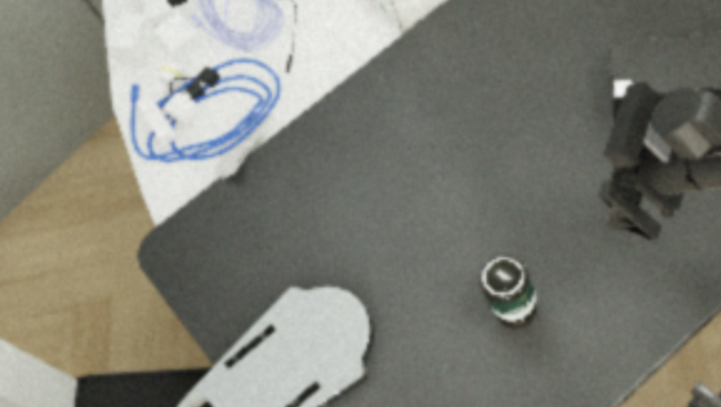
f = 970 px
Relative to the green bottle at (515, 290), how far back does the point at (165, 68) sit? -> 48 cm
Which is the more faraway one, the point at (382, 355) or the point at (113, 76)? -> the point at (113, 76)
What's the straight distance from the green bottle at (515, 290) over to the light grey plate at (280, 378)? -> 36 cm
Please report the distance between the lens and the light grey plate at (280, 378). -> 135 cm
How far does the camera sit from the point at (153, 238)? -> 155 cm
